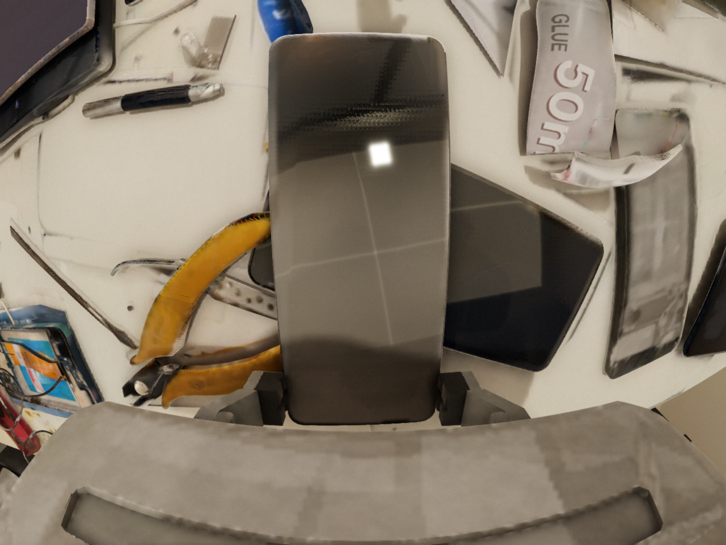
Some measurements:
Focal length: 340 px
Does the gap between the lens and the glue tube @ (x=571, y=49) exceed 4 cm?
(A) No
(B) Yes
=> B
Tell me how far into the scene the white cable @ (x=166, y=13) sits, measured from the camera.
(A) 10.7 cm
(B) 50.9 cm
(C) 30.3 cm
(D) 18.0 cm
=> A
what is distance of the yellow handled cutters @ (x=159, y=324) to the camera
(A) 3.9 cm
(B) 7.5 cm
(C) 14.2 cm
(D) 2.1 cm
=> C
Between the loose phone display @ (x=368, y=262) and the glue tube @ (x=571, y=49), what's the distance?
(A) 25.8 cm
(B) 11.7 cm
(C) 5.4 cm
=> B
